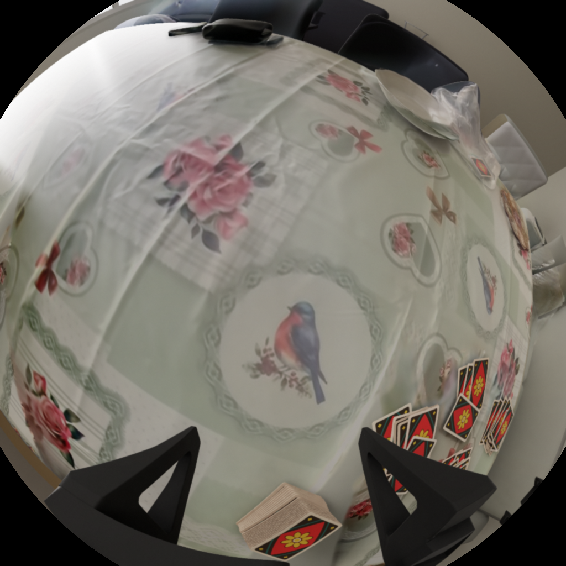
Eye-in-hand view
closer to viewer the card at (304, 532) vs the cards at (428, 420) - the card
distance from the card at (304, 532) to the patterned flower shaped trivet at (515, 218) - 0.757 m
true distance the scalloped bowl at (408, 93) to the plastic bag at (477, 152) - 0.228 m
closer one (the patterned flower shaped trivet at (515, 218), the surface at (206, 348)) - the surface at (206, 348)
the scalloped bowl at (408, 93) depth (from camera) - 0.333 m
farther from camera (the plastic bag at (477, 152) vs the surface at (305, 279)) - the plastic bag at (477, 152)
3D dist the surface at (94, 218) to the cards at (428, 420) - 0.443 m
